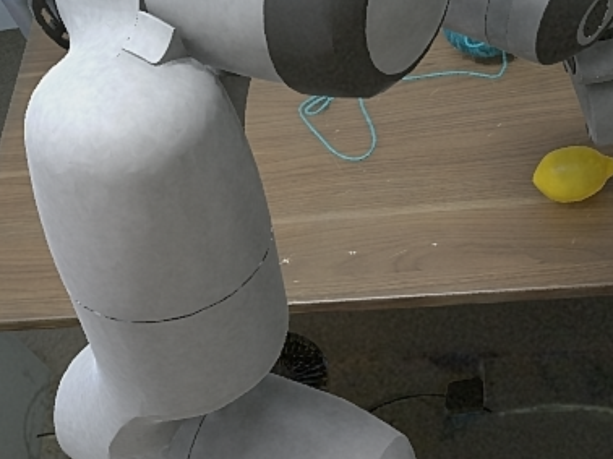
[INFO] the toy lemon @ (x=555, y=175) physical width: 6.9 cm.
